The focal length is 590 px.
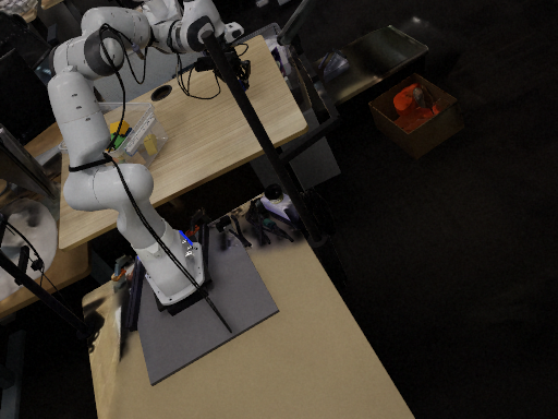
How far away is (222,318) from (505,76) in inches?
83.99

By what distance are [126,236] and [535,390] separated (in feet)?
4.63

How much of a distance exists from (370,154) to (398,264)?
713mm

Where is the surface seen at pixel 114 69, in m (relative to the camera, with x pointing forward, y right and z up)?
(1.419, -0.392, 0.334)

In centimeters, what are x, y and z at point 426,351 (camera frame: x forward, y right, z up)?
(219.7, 54.6, -52.6)

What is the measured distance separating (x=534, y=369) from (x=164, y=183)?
139.1 cm

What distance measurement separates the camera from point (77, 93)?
141.3 centimetres

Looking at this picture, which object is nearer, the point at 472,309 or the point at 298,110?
the point at 298,110

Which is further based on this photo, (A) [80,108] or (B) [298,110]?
(B) [298,110]

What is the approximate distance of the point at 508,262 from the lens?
2306mm

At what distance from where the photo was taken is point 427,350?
2198 mm

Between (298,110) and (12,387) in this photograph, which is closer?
(298,110)

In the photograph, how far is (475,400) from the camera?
201.5 cm

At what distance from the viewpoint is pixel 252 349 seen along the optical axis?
1.51 metres

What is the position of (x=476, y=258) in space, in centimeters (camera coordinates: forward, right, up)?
(237.2, 79.0, -19.4)

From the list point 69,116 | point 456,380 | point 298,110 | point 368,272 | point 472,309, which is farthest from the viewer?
point 368,272

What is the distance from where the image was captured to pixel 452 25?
3424 mm

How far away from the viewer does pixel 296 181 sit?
94.03 inches

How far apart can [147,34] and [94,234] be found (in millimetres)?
691

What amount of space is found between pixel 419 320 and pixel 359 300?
27.0cm

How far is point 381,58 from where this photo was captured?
3.05 m

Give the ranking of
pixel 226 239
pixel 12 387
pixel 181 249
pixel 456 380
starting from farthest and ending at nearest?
pixel 12 387
pixel 456 380
pixel 226 239
pixel 181 249

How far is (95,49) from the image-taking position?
55.07 inches
